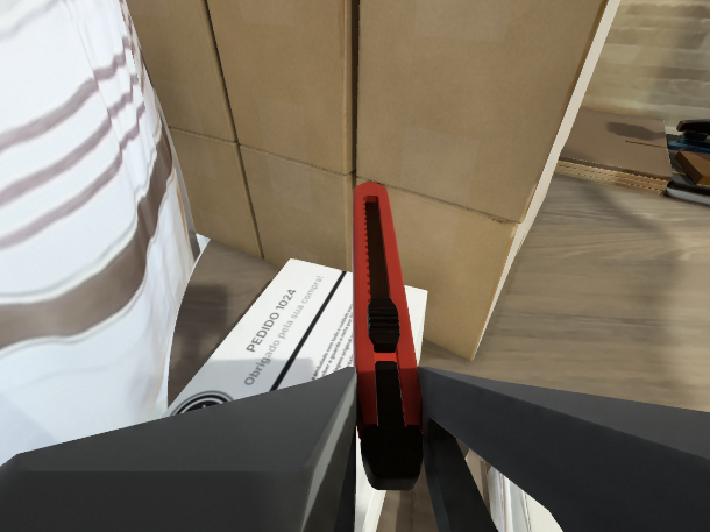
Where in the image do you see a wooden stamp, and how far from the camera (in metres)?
(703, 170), 0.453 metres

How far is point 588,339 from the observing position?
0.297 metres

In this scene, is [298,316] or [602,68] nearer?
[298,316]

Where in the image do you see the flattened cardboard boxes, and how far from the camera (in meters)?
[617, 144], 0.536 meters

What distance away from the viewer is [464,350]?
27.7 cm

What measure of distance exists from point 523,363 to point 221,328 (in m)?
0.251

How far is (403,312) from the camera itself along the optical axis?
10.5 cm

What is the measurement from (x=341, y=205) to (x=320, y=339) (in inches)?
4.17

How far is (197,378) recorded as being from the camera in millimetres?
186

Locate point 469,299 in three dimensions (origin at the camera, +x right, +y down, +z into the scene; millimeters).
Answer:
(80, 23, 247)

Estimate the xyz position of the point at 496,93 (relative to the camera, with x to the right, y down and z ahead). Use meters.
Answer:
(0.068, -0.083, 0.169)

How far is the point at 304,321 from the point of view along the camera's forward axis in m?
0.214

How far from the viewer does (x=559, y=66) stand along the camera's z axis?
151 millimetres

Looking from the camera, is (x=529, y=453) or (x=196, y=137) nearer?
(x=529, y=453)

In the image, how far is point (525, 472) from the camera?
0.039m

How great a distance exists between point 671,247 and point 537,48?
1.199 ft

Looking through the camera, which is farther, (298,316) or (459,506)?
(298,316)

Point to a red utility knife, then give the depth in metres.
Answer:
(395, 371), 0.090 metres

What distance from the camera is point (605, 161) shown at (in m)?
0.493

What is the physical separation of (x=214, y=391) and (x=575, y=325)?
0.960 ft
